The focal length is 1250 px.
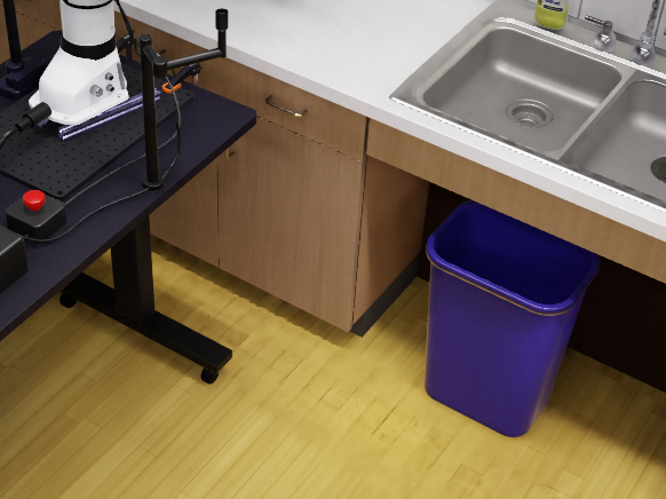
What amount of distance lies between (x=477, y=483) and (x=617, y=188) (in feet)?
2.95

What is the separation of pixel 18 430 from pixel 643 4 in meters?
1.88

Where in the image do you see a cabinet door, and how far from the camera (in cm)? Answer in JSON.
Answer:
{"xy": [300, 252], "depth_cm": 328.7}

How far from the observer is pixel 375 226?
126.55 inches

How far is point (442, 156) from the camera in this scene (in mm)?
2821

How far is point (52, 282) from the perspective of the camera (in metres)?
2.36

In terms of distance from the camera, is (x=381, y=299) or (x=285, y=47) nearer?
(x=285, y=47)

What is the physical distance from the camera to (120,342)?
341.0 cm

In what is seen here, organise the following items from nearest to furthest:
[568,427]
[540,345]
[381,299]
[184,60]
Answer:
[184,60] < [540,345] < [568,427] < [381,299]

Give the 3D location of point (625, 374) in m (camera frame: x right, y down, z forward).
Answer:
(0.800, 0.343, 3.416)

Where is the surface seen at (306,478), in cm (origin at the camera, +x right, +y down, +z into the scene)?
(-6.7, 56.9, 309.9)

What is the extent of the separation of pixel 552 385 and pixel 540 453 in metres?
0.18

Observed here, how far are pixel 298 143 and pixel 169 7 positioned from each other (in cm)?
46.3

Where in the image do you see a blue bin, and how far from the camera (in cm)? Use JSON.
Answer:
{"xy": [512, 367], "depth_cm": 304.7}

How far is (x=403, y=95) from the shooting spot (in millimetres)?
2831

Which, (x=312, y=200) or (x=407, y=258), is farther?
(x=407, y=258)

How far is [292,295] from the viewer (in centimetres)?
340.8

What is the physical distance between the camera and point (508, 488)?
3109mm

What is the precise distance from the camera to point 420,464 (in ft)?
10.34
